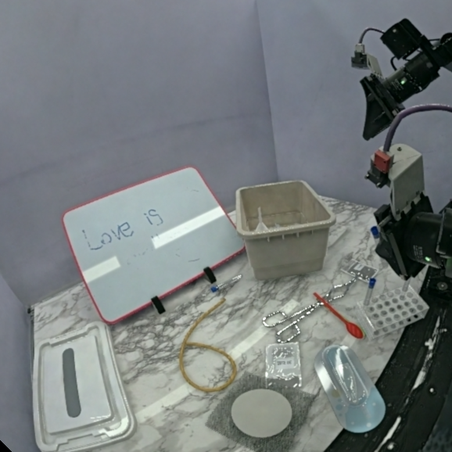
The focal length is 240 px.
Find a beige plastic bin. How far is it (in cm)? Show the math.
Position in the image: (266, 260)
Opposite edges: (238, 236), (336, 222)
Size in the image = √((336 - 238)² + (236 - 222)²) = 99 px
Real size ≈ 20.3 cm
Depth = focal length × real size / size in the image = 240 × 20.3 / 99 = 49.2 cm
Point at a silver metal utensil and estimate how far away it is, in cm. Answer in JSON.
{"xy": [320, 302], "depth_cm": 44.0}
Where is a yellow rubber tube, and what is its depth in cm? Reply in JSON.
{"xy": [234, 365], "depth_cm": 33.3}
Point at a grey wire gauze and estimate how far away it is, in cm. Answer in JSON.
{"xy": [252, 415], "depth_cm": 23.9}
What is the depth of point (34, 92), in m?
0.40
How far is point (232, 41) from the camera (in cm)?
80.4
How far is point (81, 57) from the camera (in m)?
0.47
